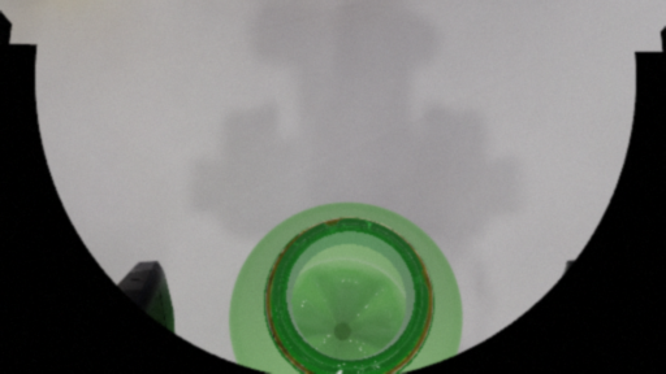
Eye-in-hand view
Point (x=154, y=174) lies at roughly 0.387 metres from the camera.
The segment joining point (x=411, y=100) and point (x=467, y=322) has a length of 0.111 metres.
Along the camera's viewing axis, point (x=388, y=162) is 0.387 metres out.
The image puts point (x=467, y=322) at a depth of 0.372 metres.
In the real scene, point (x=388, y=162) and point (x=197, y=200) are separated by 0.095 metres, point to point.
The distance of point (x=528, y=124) from point (x=154, y=174) is about 0.185 metres.
Along the camera's viewing axis, point (x=528, y=124) is 0.391 metres out.
The estimated depth of point (x=411, y=100) from the camera is 0.394 metres.
